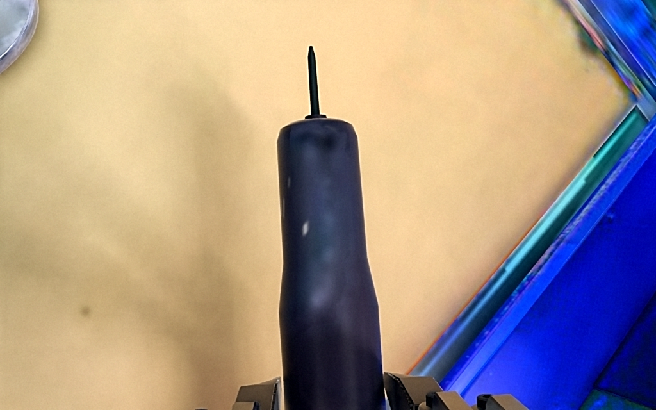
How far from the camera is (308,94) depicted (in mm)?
292

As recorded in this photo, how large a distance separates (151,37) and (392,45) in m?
0.119

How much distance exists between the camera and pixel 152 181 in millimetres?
267

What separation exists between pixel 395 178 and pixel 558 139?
10.3 cm

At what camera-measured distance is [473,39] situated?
321 millimetres

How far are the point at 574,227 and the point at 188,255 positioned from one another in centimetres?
19.1

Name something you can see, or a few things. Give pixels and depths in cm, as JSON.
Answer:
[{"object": "black electric screwdriver", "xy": [340, 303], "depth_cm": 20.4}]

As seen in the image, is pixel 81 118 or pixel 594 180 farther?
pixel 594 180

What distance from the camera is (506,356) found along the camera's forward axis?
0.320m

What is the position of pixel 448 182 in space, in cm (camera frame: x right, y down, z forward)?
(6.3, -1.2, 31.3)

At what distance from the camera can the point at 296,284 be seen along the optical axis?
0.682ft

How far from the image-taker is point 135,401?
0.856ft

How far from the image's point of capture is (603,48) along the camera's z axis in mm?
349

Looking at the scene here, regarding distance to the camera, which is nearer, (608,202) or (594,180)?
(608,202)

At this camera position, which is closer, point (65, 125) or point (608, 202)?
point (65, 125)

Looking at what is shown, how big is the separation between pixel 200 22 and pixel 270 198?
0.088m

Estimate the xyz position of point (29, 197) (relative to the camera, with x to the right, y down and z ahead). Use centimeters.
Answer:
(-12.6, -0.3, 25.2)

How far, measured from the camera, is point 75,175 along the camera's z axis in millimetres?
257
